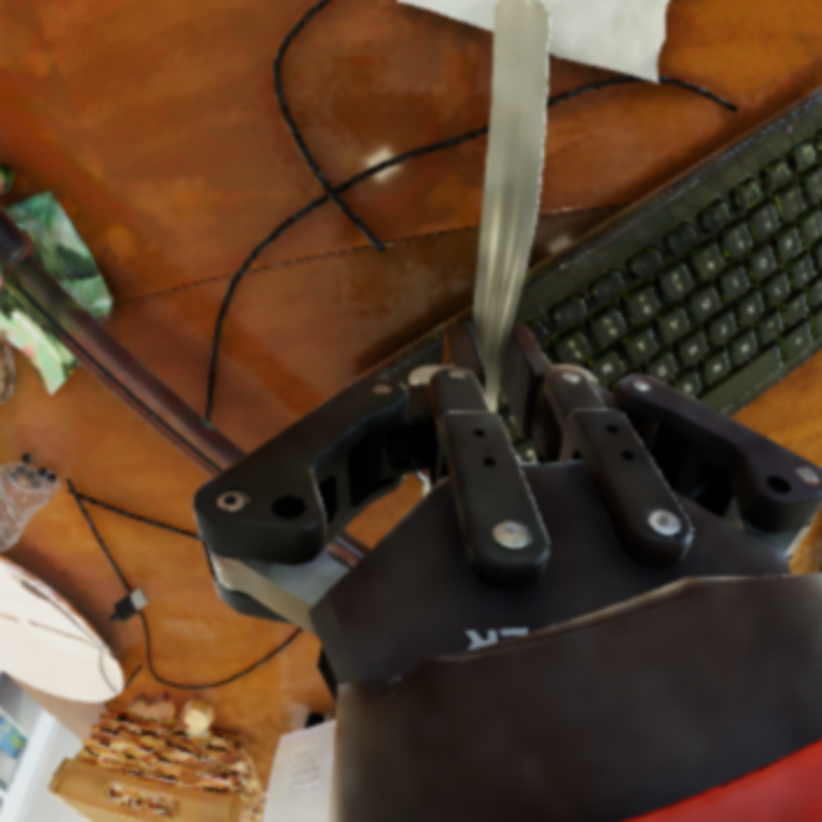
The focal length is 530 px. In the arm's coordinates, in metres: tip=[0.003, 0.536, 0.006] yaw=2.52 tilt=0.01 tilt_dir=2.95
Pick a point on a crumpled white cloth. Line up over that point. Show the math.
Crumpled white cloth: at (598, 8)
Going straight down, the gripper lands at: (460, 288)
Error right in the image ≈ 0.048 m
Error up in the image ≈ 0.123 m
Image right, in the arm's axes = (cos(yaw), sin(yaw)) = (cos(2.52), sin(2.52)) = (-0.813, 0.582)
Image up, in the arm's axes = (-sin(yaw), cos(yaw)) = (-0.582, -0.813)
Move = error right × image right + error up × image up = 0.048 × (-0.813, 0.582) + 0.123 × (-0.582, -0.813) = (-0.111, -0.072) m
Goal = tip + move = (0.003, 0.536) + (-0.111, -0.072) = (-0.108, 0.464) m
Distance to move = √((-0.111)² + (-0.072)²) = 0.132 m
Lined up before moving (within 0.02 m)? 0.132 ≥ 0.02, so no
